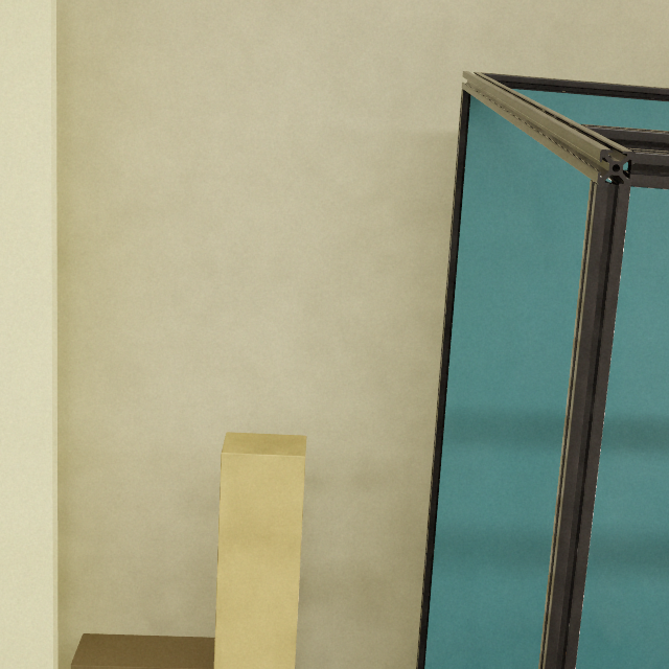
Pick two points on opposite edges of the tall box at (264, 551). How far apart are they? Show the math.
Actual span ≈ 10.0 cm
Edges: (217, 550), (300, 553)
Span in the image = √((300 - 217)² + (553 - 550)²) = 83 px
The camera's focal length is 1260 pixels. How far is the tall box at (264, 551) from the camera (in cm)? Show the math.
Depth = focal length · actual span / span in the image = 1260 · 10.0 / 83 = 151.8 cm
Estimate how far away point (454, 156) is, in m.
1.652
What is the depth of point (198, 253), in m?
1.662
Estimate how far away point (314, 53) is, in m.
1.605
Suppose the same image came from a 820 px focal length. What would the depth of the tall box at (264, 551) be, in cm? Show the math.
Depth = focal length · actual span / span in the image = 820 · 10.0 / 83 = 98.8 cm
